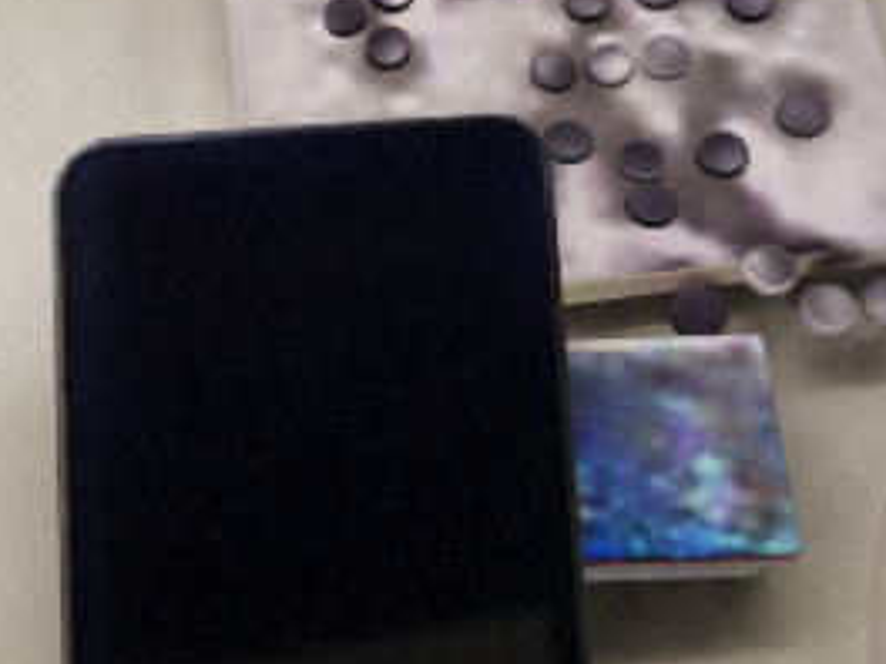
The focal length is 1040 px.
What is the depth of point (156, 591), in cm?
15.0
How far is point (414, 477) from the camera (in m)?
0.151
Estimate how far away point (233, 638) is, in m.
0.149
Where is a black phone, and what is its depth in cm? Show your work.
Pixel: (307, 363)
Opposite edges: (60, 646), (589, 634)
Size in the image = √((589 − 60)² + (646 − 634)²) = 529 px
True size ≈ 7.5 cm
Distance = focal length × true size / size in the image = 1040 × 7.5 / 529 = 14.7 cm
